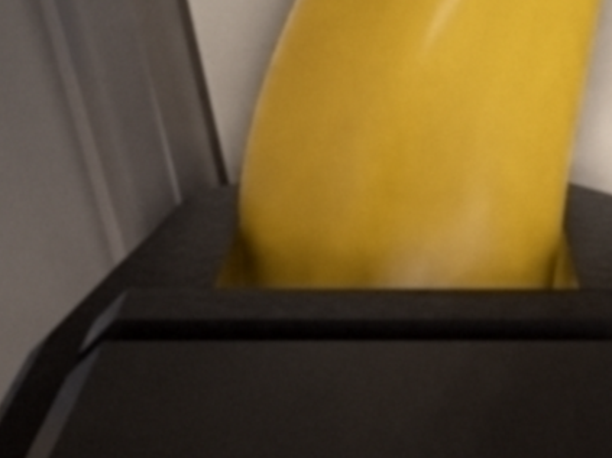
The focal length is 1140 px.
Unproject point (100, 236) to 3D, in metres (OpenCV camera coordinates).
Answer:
(-0.036, 0.001, 0.206)

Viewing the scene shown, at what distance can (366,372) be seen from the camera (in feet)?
0.17

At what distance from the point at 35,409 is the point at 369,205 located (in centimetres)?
3.2

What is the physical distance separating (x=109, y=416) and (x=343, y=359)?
1.1 centimetres

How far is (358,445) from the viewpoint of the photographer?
46 mm

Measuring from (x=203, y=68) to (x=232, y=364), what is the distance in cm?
8.2

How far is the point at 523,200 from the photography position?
10.2 cm

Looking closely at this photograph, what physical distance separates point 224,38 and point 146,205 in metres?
0.02

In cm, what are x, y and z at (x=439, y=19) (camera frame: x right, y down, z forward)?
(1.1, -1.8, 9.5)

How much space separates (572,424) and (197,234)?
2.73 inches

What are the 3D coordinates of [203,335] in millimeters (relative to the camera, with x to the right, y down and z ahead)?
(-5, 5, 56)

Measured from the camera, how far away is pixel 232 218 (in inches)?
4.54

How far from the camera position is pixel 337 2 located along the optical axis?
0.334 ft

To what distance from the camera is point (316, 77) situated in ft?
0.34

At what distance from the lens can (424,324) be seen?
2.16 inches

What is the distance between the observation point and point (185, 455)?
0.05 metres

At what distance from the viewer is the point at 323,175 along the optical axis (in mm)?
101
